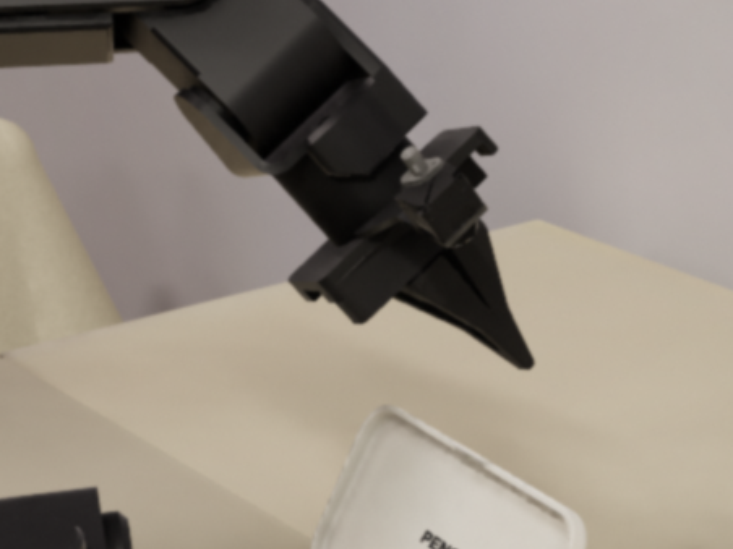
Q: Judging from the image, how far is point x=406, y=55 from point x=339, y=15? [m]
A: 0.10 m.
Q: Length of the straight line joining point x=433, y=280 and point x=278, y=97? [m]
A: 0.11 m.
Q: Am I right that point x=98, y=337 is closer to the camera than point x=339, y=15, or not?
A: Yes.
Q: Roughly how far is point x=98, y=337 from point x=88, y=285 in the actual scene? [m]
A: 0.77 m.
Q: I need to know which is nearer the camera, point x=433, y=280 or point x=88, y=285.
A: Point x=433, y=280.
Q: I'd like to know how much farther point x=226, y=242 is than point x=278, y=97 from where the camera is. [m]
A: 1.34 m.
